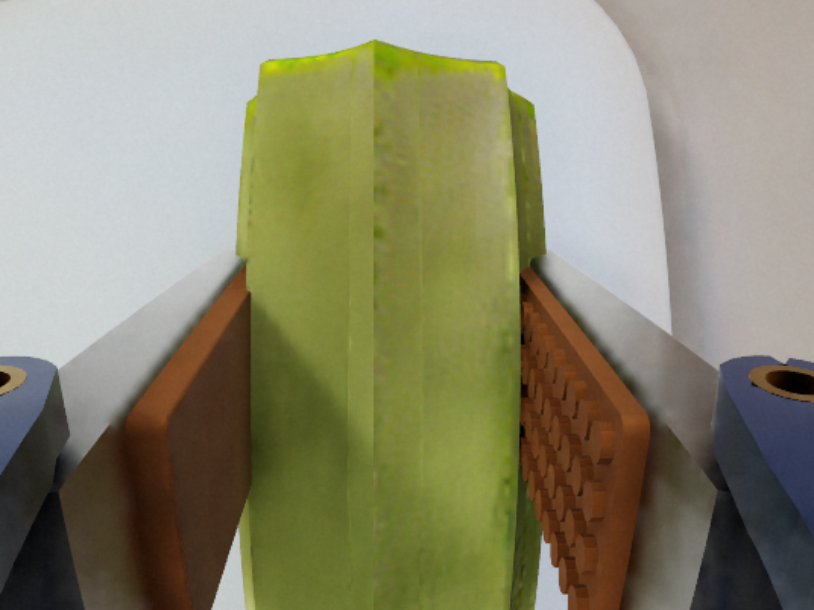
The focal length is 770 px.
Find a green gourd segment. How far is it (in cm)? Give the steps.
Pixel: (398, 371)
Endpoints: (250, 359), (520, 359)
Size in the image = 520 - 250 = 270 px
Physical size ~ 2.9 cm
Depth = focal length * physical size / size in the image = 770 * 2.9 / 270 = 8.3 cm
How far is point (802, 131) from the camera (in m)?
0.165
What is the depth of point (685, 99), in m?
0.166
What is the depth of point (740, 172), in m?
0.166
